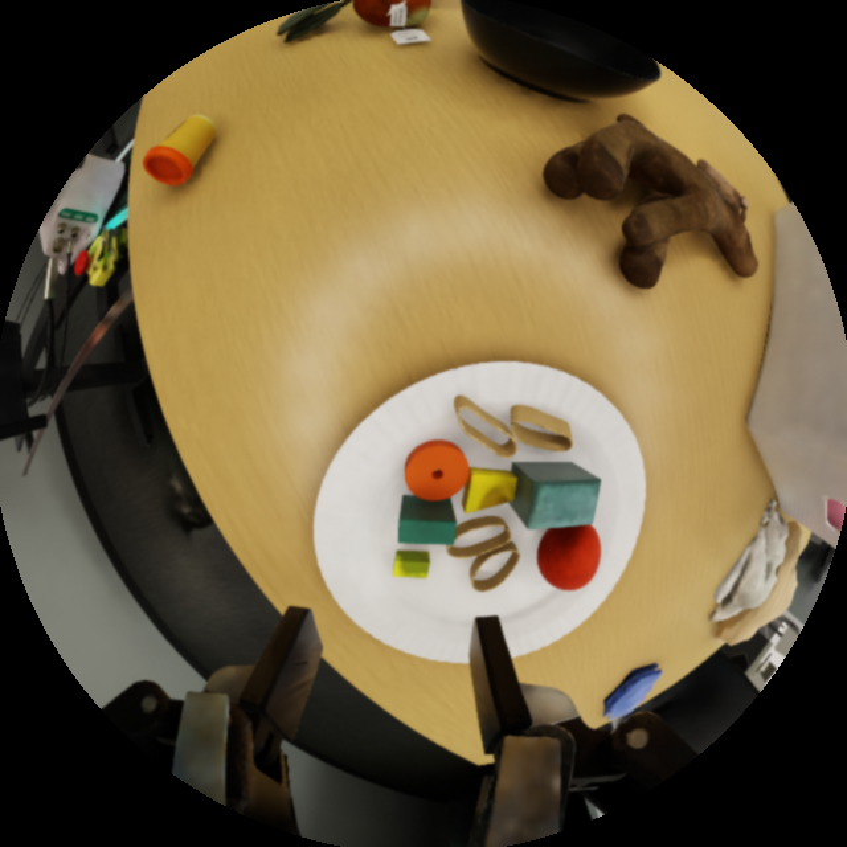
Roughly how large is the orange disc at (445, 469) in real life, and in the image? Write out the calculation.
Physical span ≈ 3.5 cm
Endpoints: (404, 469), (469, 469)
Span in pixels = 469 - 404 = 65 px
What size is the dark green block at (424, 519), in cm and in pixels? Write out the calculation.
Physical span ≈ 2.9 cm
Endpoints: (398, 519), (456, 521)
Span in pixels = sqrt((456 - 398)^2 + (521 - 519)^2) = 58 px
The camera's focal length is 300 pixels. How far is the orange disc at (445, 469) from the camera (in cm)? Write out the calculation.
Distance from the camera = focal length * physical span / span in pixels = 300 * 3.5 / 65 = 16.2 cm
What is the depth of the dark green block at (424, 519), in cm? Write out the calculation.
Distance from the camera = focal length * physical span / span in pixels = 300 * 2.9 / 58 = 15.0 cm
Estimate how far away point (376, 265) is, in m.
0.153
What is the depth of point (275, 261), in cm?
15.2
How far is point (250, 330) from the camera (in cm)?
16.0
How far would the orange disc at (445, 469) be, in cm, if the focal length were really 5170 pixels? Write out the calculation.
Distance from the camera = focal length * physical span / span in pixels = 5170 * 3.5 / 65 = 278.4 cm
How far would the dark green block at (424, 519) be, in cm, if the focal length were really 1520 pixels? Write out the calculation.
Distance from the camera = focal length * physical span / span in pixels = 1520 * 2.9 / 58 = 76.0 cm
